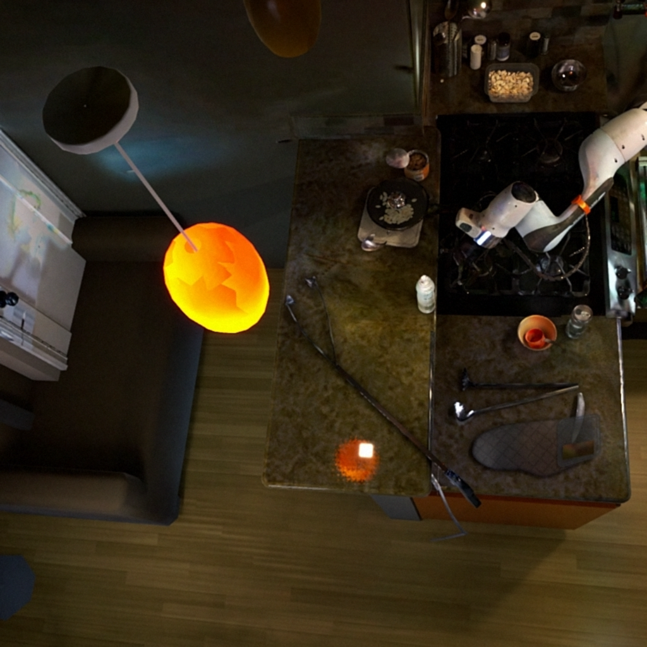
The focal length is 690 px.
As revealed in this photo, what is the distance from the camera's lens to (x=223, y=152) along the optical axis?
8.398 ft

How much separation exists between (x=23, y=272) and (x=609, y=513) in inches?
100.46

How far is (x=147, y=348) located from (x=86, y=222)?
0.628 metres

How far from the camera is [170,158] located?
263.2cm

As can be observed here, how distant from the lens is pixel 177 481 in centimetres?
305.9

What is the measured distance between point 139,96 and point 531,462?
5.618 ft

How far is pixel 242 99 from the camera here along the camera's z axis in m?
2.262

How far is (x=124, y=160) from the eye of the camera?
8.771 ft

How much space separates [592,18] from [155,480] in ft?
7.951

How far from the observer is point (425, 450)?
6.404 ft

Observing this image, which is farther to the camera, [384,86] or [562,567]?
[562,567]

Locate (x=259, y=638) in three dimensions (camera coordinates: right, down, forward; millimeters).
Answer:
(-268, 1316, 2880)

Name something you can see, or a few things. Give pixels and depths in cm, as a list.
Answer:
- black stove grate (513, 158): 238.8 cm
- grey oven mitt (512, 439): 206.5 cm
- round pan (393, 216): 218.1 cm
- white spray bottle (427, 297): 199.8 cm
- shaker (579, 314): 204.8 cm
- shiny metal utensil (460, 417): 211.5 cm

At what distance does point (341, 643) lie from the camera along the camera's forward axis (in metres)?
2.819

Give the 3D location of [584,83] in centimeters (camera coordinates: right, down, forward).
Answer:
(94.7, -87.2, 250.5)

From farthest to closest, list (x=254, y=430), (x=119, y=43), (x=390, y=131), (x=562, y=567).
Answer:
(x=254, y=430)
(x=562, y=567)
(x=390, y=131)
(x=119, y=43)

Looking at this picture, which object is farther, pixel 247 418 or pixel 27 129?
pixel 247 418

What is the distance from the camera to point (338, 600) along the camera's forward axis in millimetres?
2880
